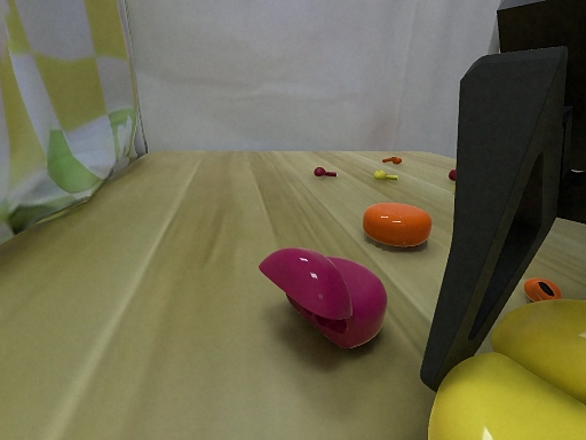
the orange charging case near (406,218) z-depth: 20.0 centimetres
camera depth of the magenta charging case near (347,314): 10.3 centimetres
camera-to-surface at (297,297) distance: 10.3 centimetres
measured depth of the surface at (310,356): 11.6 centimetres
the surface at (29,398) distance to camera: 9.7 centimetres
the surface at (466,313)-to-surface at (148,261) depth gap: 11.8 centimetres
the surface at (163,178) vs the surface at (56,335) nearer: the surface at (56,335)
